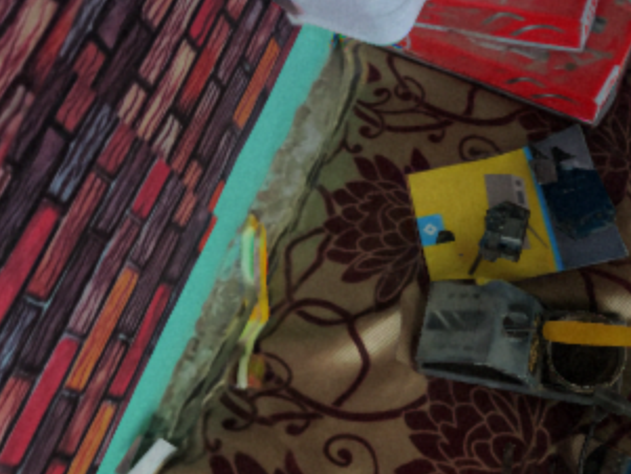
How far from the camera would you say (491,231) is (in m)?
0.709

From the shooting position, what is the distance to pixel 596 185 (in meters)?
0.701

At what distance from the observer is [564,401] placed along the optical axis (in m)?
0.640

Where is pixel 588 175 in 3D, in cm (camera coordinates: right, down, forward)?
(26.2, -5.9, 70.7)

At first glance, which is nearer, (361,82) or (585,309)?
(585,309)

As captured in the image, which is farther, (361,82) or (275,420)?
(361,82)

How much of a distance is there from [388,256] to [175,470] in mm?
261

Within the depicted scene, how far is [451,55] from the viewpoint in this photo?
754 millimetres

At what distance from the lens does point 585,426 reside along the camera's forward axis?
2.068 ft

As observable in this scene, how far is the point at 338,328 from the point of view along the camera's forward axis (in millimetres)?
709

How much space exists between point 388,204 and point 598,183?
204mm

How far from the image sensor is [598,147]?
710 mm

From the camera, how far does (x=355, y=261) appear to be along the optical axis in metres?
0.736

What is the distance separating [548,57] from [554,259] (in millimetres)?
196

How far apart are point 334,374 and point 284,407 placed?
0.169ft

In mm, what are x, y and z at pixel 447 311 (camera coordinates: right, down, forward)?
(111, 62, 639)
